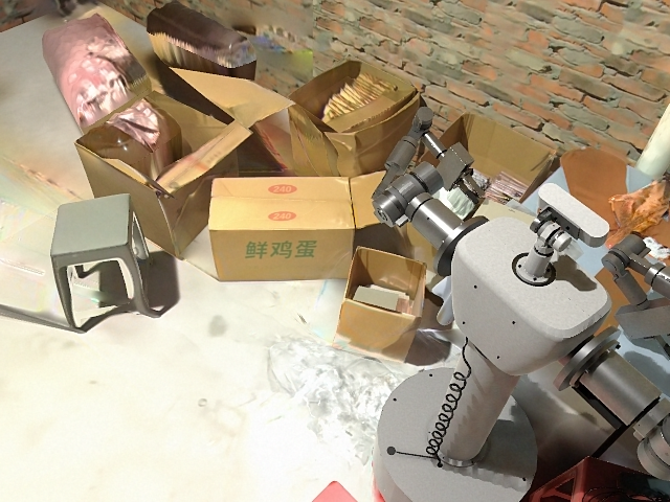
Q1. The grey plastic stool near (x=74, y=245) and the clear plastic scrap near (x=352, y=414): distance?
A1. 1.19 metres

Q2. The small open cardboard box near (x=382, y=271) and the spot at (x=456, y=418): distance?
A2. 0.87 metres

Q3. The spot at (x=370, y=176) and the spot at (x=321, y=74): distance?
A3. 0.57 metres

Q4. The spot at (x=409, y=481) and the spot at (x=192, y=133): distance?
A4. 1.96 metres

Q5. The spot at (x=296, y=168) and the spot at (x=340, y=334): distance?
A5. 1.06 metres

Q6. how about the small open cardboard box near (x=382, y=271), is it farther than 1 metre from the camera
A6. Yes

Q7. Does the grey plastic stool near (x=74, y=245) lie farther from the camera than the spot at (x=409, y=481)?
A7. Yes

Q8. How far is the clear plastic scrap near (x=352, y=414) from where the picture was taken?
A8. 2.16 metres

